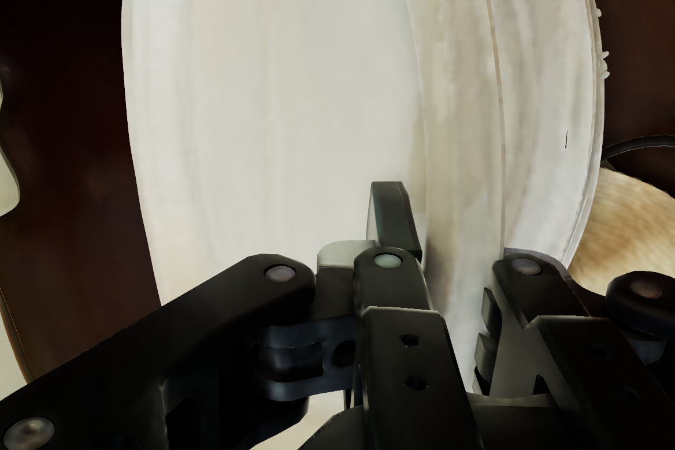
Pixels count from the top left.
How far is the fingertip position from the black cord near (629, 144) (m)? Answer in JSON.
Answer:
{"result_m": 0.117}
